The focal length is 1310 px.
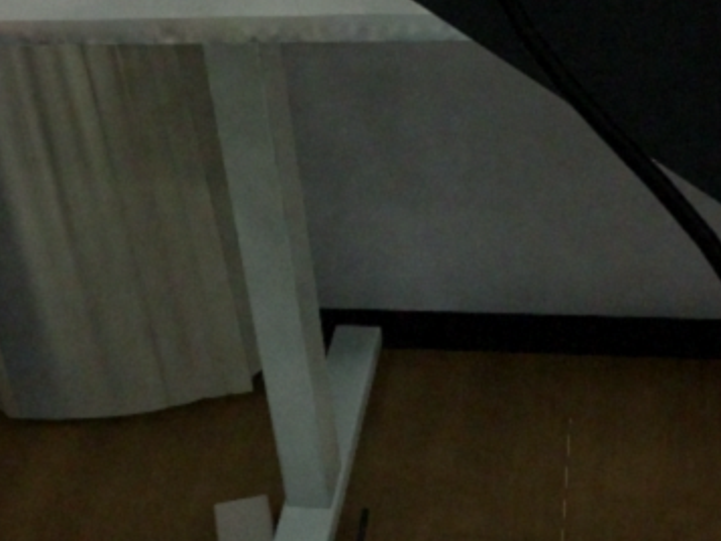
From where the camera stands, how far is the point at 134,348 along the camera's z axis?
157.1cm

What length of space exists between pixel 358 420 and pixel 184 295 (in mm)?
253

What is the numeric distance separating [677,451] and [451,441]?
261mm

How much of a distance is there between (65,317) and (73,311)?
0.014m

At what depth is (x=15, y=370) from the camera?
5.231 feet

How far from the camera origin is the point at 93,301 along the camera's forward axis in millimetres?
1525

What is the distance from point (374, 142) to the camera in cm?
156.0

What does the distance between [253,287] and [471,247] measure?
429mm

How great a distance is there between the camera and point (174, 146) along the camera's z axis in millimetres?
1434

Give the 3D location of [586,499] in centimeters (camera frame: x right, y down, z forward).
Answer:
(25.2, 25.6, 145.8)

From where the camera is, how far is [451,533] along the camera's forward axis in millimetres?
1436

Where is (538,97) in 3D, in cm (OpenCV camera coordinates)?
(20.1, -19.5, 148.9)

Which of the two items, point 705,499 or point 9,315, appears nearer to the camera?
point 705,499

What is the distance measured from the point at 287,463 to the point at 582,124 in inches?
19.99

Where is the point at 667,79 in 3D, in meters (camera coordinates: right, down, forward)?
(0.112, -0.070, 0.482)

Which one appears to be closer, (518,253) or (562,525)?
(562,525)

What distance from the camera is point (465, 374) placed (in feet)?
5.413

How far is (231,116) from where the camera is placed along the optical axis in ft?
3.786

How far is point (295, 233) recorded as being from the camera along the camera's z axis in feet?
4.105

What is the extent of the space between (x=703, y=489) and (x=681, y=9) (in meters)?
1.080

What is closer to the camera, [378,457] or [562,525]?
[562,525]
